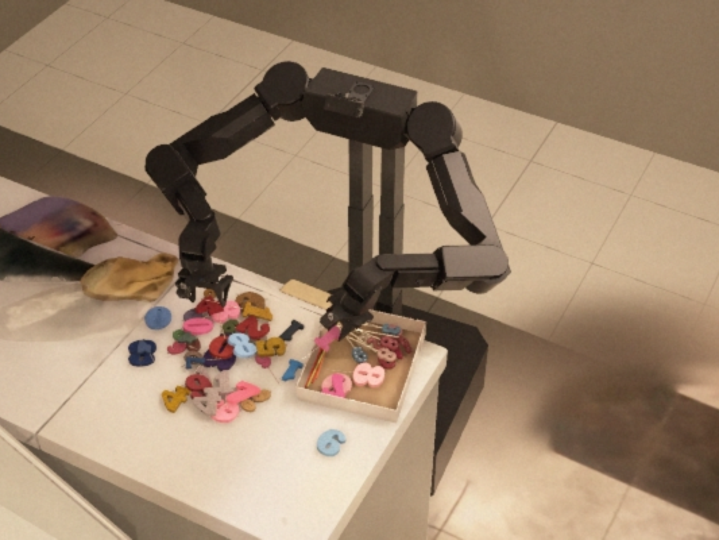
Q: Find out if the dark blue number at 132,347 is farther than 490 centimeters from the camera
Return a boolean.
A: False
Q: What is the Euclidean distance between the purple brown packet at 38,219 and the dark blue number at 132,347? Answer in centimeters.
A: 56
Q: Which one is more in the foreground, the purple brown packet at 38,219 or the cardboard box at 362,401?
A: cardboard box
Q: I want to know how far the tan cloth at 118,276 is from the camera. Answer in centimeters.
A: 307
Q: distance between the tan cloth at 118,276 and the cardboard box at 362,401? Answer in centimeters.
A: 72
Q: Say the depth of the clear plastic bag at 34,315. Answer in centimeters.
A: 301
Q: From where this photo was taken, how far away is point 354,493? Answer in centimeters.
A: 266
